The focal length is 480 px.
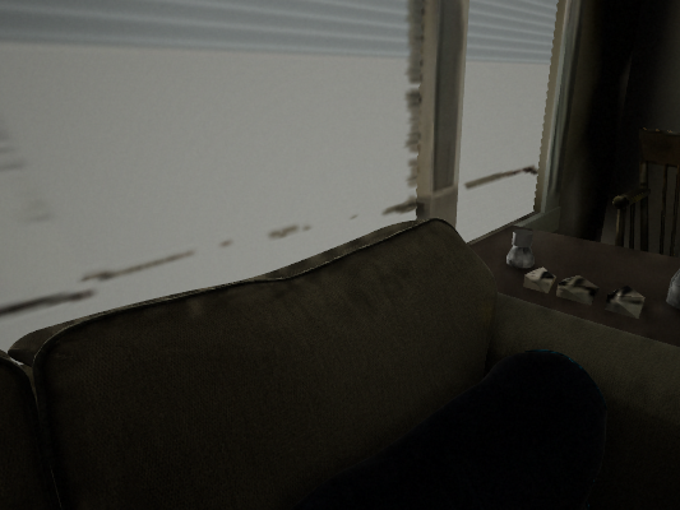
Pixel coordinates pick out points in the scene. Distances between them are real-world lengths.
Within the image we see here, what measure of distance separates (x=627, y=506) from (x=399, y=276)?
1.440 ft

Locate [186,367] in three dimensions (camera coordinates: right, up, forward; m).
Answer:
(-0.150, -0.112, 0.478)

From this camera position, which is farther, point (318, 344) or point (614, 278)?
point (614, 278)

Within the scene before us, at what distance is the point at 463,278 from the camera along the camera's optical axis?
715 millimetres

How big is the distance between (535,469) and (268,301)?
344 mm

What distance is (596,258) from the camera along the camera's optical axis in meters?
1.15

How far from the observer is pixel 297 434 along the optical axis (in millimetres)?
513

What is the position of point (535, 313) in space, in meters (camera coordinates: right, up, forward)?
(0.330, -0.098, 0.786)

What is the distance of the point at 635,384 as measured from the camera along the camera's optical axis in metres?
0.60

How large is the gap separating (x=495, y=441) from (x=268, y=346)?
0.26 meters

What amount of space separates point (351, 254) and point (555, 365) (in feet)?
1.01

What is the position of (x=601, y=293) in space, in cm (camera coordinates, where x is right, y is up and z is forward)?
(54.3, -8.1, 95.7)

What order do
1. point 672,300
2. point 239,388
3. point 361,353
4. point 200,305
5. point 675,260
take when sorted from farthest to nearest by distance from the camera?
point 675,260
point 672,300
point 361,353
point 200,305
point 239,388

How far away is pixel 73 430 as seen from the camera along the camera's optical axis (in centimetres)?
43.4

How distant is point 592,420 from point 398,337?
24.4 centimetres

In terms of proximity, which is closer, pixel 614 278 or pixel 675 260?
pixel 614 278

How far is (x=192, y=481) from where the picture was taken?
0.45 m

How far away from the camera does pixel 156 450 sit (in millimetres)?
447

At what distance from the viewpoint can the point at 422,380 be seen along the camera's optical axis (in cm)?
62.2

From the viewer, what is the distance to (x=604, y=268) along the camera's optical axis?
1085 millimetres

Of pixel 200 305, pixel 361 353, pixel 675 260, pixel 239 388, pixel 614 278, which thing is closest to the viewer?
pixel 239 388

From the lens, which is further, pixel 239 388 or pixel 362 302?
pixel 362 302

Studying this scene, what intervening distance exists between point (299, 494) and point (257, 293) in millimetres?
227
